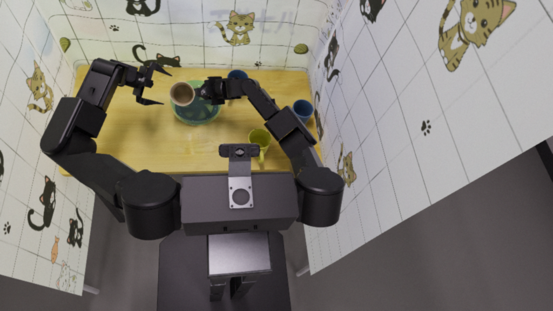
the spot at <217, 288> observed depth - 1.11 m
the spot at <143, 247> rearward offset from the spot at <177, 104> - 0.62 m
the beige mug at <183, 91> → the spot at <406, 244> length - 1.63 m
far object the spot at <216, 157> vs the spot at <214, 193> - the spot at <216, 157>
